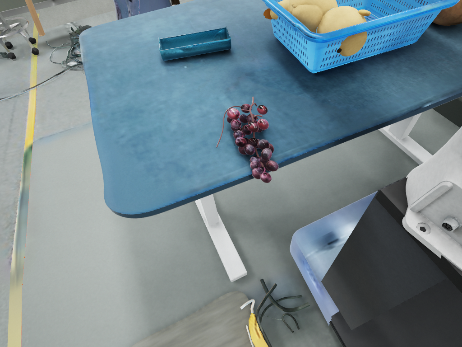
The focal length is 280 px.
width across the teal trough at (167, 51): 0.060m
length (the teal trough at (167, 51)): 0.176m
camera depth of the teal trough at (167, 51): 0.654m
